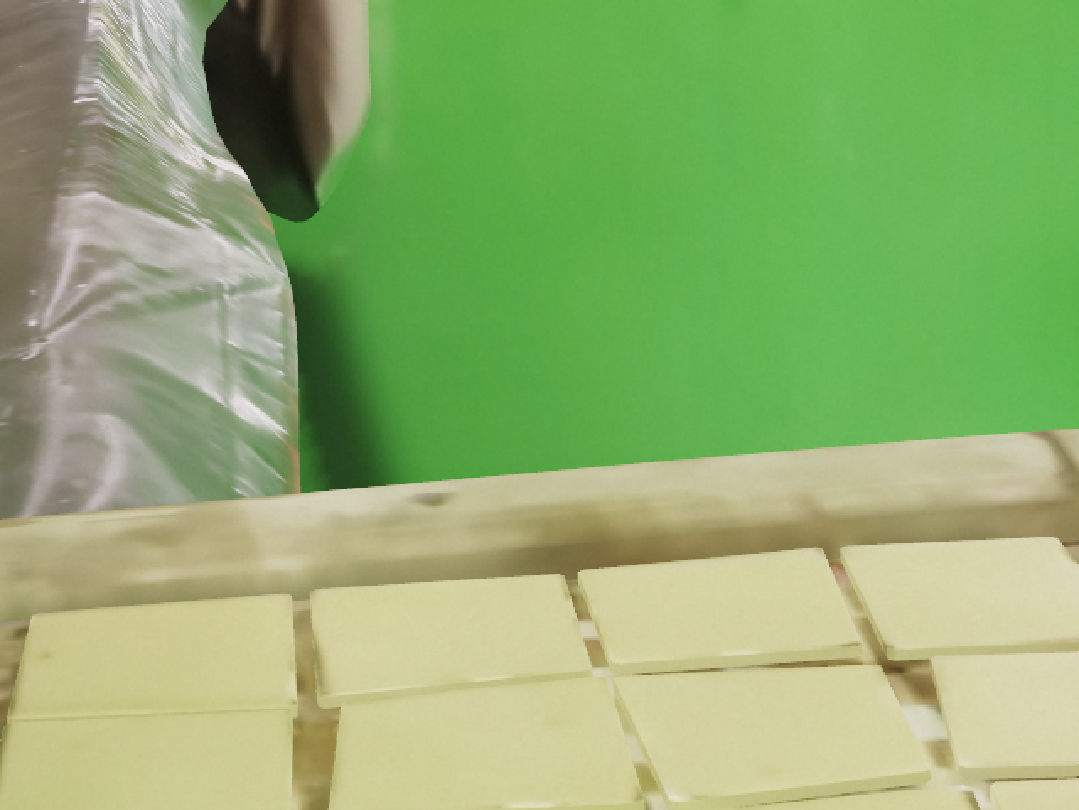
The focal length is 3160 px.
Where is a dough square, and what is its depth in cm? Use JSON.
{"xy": [155, 658], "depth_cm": 51.2}
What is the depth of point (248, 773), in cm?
47.0
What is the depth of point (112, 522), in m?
0.553
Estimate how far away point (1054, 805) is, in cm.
45.3
